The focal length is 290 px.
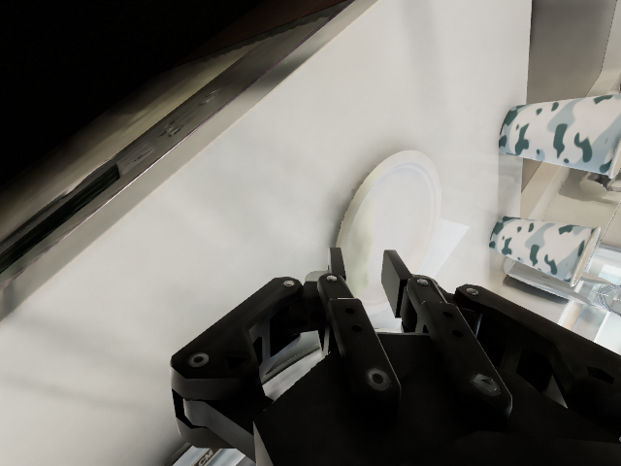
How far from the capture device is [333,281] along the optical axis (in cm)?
12.1

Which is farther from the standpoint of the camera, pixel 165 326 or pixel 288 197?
pixel 288 197

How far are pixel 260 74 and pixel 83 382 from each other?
21.4 centimetres

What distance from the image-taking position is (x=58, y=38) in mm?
685

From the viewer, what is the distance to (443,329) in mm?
87

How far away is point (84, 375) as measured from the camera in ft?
0.458

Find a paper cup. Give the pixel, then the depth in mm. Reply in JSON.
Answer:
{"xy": [546, 247], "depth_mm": 402}

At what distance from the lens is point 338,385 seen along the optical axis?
0.244 ft

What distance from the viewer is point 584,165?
31.2 centimetres

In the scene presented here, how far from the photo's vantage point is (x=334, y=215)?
217 mm

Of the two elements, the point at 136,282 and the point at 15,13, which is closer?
the point at 136,282

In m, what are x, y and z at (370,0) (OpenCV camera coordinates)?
(0.040, -0.155, 0.192)

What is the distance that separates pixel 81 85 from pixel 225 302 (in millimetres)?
876

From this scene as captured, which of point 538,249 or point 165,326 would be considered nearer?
point 165,326

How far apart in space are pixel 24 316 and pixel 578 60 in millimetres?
920

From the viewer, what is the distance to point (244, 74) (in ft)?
0.776

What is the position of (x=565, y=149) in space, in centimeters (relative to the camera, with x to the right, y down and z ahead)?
(27.8, -9.1, 31.5)

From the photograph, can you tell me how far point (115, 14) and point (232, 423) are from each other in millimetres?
1017
